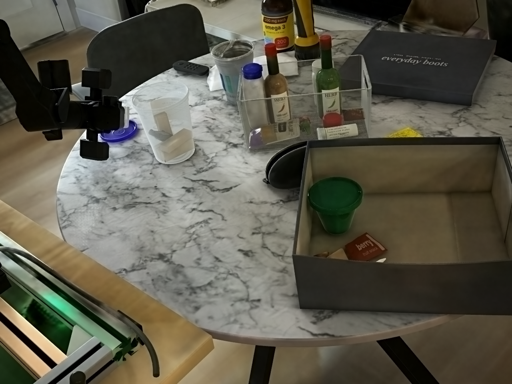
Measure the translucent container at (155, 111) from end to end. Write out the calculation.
Physical span ≈ 16.8 cm
Endpoints: (158, 82), (167, 163)
Span in pixels = √((167 − 158)² + (163 − 82)²) = 81 px
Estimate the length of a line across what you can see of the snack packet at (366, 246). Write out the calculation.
Physical span ≈ 5.4 cm
Endpoints: (348, 255), (377, 241)
Span in pixels = √((377 − 348)² + (255 − 241)²) = 32 px
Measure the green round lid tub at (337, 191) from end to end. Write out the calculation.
Physical span ≈ 8.5 cm
Endpoints: (322, 223), (344, 177)
Span in pixels = √((344 − 322)² + (223 − 177)²) = 51 px
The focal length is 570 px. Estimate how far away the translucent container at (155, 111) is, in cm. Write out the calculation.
Distance from the camera = focal length × physical span / span in pixels = 570 × 16.8 / 81 = 118.2 cm
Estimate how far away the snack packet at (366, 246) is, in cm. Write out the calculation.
Distance from the camera = focal length × physical span / span in pixels = 570 × 5.4 / 32 = 96.2 cm
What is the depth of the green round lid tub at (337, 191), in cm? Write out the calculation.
Distance from the camera = focal length × physical span / span in pixels = 570 × 8.5 / 51 = 95.0 cm
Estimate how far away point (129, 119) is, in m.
1.35
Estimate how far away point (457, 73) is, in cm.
125.5
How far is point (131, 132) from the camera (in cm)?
128.7
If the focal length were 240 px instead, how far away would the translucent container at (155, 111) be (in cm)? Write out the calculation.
Distance from the camera = focal length × physical span / span in pixels = 240 × 16.8 / 81 = 49.8 cm
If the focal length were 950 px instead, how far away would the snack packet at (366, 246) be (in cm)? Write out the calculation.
Distance from the camera = focal length × physical span / span in pixels = 950 × 5.4 / 32 = 160.3 cm
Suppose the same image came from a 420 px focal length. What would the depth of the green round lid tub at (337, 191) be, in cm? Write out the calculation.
Distance from the camera = focal length × physical span / span in pixels = 420 × 8.5 / 51 = 70.0 cm
